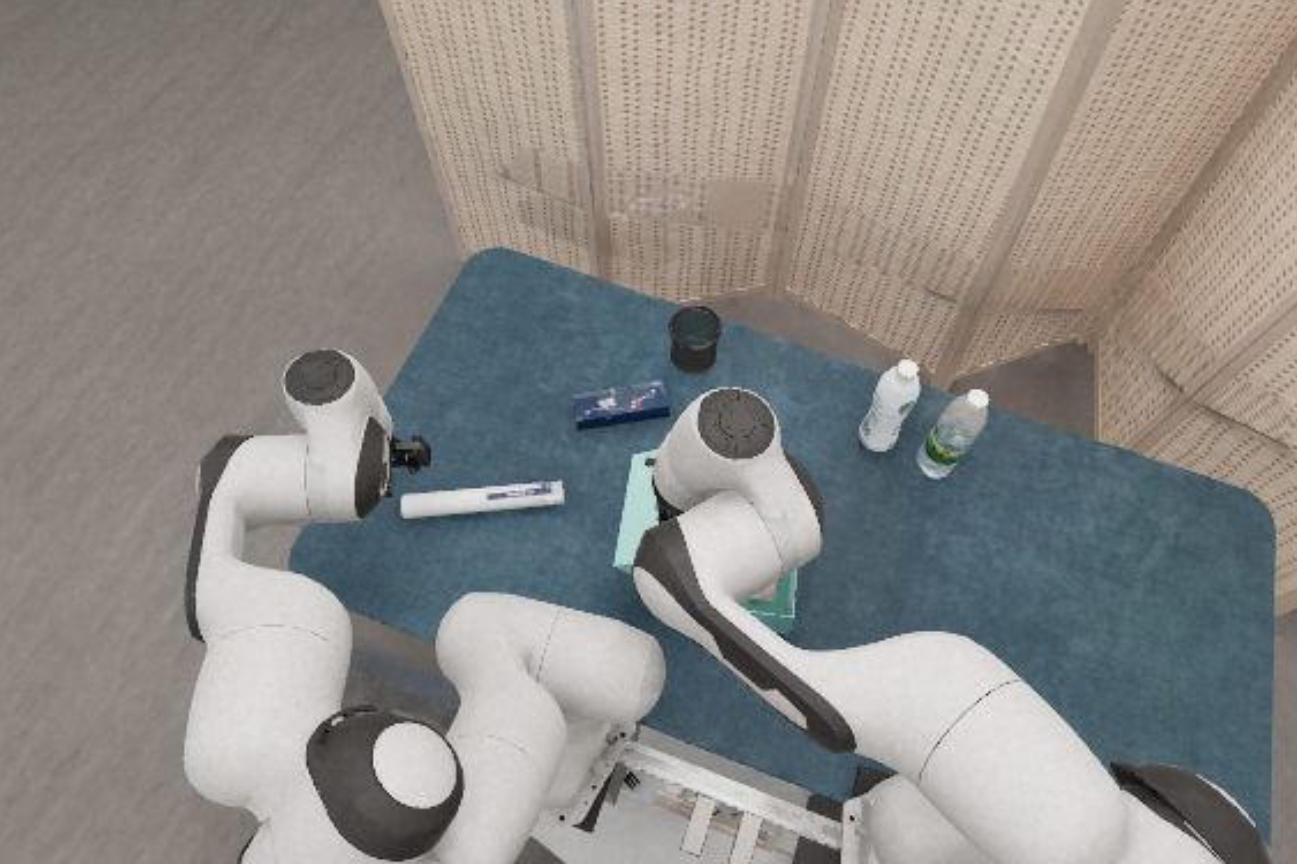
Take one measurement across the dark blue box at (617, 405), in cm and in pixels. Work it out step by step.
Physical size ≈ 15.6 cm
Edges: (574, 413), (665, 398)
Size in the image = √((665 - 574)² + (413 - 398)²) = 92 px
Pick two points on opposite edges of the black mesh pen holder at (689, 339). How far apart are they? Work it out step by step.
Physical size ≈ 12.0 cm
Edges: (694, 304), (694, 373)
Size in the image = 373 - 304 = 69 px
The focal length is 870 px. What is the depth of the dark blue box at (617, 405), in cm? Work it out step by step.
Depth = focal length · physical size / size in the image = 870 · 15.6 / 92 = 147.5 cm
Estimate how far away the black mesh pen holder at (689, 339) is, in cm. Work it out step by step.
Depth = focal length · physical size / size in the image = 870 · 12.0 / 69 = 151.3 cm
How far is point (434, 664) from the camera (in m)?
2.004
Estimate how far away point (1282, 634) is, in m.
2.174
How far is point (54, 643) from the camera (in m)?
1.971
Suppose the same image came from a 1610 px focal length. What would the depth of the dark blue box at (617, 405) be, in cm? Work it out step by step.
Depth = focal length · physical size / size in the image = 1610 · 15.6 / 92 = 273.0 cm
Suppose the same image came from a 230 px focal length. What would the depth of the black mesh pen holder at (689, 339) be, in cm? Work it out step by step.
Depth = focal length · physical size / size in the image = 230 · 12.0 / 69 = 40.0 cm
